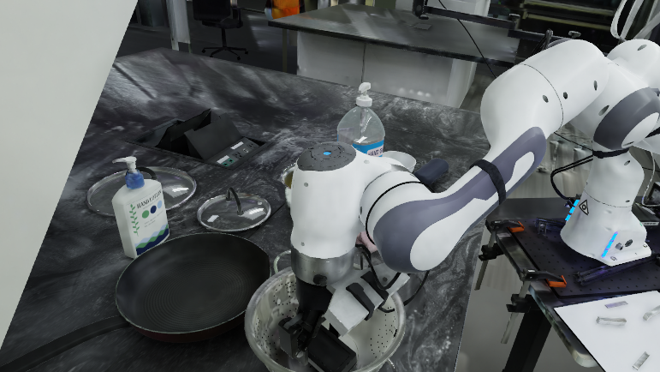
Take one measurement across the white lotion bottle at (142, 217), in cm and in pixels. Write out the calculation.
Actual span ≈ 9.5 cm
Edges: (117, 224), (165, 212)
Span in the image = √((165 - 117)² + (224 - 212)²) = 49 px
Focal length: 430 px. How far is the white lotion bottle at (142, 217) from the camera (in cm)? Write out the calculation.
Depth = focal length · actual span / span in the image = 430 · 9.5 / 49 = 83.4 cm
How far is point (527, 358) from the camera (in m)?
1.25
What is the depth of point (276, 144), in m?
1.40
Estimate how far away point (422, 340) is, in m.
0.78
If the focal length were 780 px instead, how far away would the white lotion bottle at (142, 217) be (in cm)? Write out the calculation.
Depth = focal length · actual span / span in the image = 780 · 9.5 / 49 = 151.2 cm
